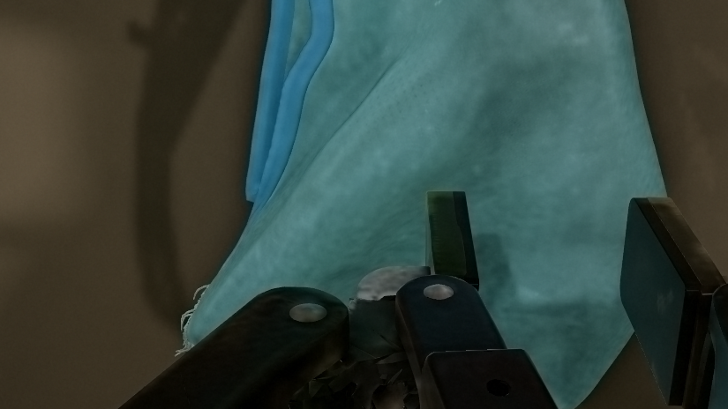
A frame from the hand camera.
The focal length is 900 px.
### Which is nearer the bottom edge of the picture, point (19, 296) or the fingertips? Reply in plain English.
Point (19, 296) is closer to the bottom edge than the fingertips.

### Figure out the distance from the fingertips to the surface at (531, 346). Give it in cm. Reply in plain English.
Measured from the fingertips, the surface at (531, 346) is 7 cm away.

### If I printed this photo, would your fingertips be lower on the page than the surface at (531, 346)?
No.

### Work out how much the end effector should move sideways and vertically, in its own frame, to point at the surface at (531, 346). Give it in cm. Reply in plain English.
To center the surface at (531, 346) on the tool axis, the gripper moves 1 cm to the right and 5 cm down.

